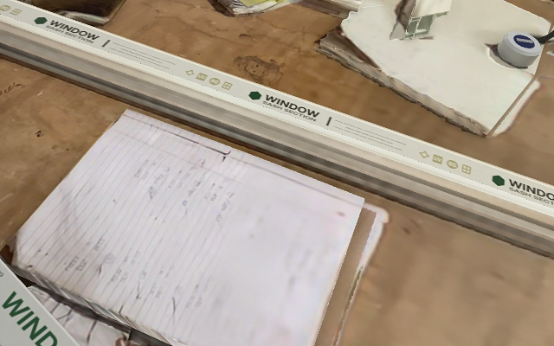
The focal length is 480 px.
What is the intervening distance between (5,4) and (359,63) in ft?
1.619

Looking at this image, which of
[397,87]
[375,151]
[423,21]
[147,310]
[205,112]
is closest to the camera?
[147,310]

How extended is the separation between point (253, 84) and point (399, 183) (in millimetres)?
218

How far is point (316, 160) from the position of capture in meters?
0.588

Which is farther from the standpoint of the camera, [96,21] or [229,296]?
[96,21]

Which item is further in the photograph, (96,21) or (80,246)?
(96,21)

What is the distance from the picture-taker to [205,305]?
444 mm

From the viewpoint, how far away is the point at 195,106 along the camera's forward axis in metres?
0.606

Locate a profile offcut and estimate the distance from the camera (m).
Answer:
[420, 16], 0.730 m

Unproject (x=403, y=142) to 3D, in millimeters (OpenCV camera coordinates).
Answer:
(151, -37, 570)

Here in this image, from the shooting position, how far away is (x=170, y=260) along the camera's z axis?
0.467 m

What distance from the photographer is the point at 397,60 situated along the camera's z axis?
72.1 centimetres

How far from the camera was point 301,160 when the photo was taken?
591 mm

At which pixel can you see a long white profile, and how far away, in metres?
(350,140), 0.562 metres

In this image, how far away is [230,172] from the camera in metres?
0.542

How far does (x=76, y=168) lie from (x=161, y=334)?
0.691 feet

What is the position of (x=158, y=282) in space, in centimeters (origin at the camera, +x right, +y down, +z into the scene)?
(-11.2, 10.4, 45.2)

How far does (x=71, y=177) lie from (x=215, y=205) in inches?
6.16

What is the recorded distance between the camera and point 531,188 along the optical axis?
55.0 centimetres
